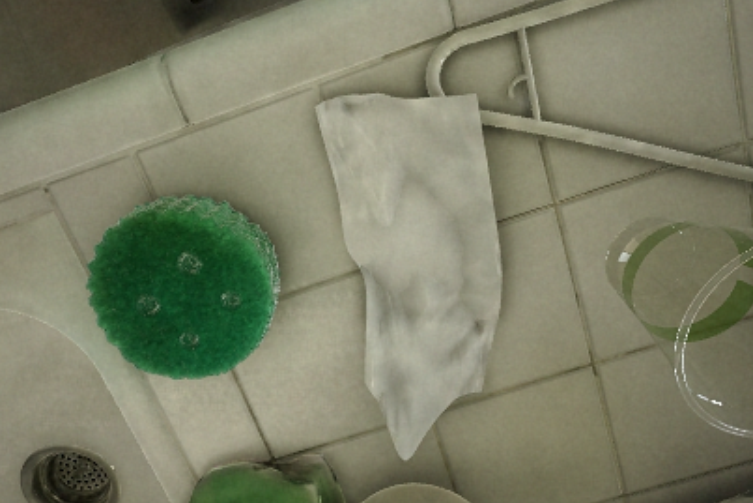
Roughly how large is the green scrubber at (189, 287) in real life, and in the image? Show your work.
Actual size ≈ 10.2 cm
Opposite edges: (86, 287), (280, 287)
Apparent size = 280 - 86 = 194 px
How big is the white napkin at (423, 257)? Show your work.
Actual size ≈ 18.8 cm
Opposite edges: (395, 97), (450, 401)
Apparent size = sqrt((450 - 395)^2 + (401 - 97)^2) = 309 px
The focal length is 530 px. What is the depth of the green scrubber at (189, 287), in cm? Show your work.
Distance from the camera = focal length * actual size / apparent size = 530 * 10.2 / 194 = 27.9 cm
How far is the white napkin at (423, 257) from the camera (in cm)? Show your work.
Distance from the camera = focal length * actual size / apparent size = 530 * 18.8 / 309 = 32.2 cm
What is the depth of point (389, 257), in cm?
31.9
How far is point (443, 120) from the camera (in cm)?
27.9
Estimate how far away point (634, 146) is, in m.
0.296
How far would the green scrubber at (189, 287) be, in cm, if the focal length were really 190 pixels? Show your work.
Distance from the camera = focal length * actual size / apparent size = 190 * 10.2 / 194 = 10.0 cm
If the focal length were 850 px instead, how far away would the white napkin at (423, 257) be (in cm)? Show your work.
Distance from the camera = focal length * actual size / apparent size = 850 * 18.8 / 309 = 51.7 cm
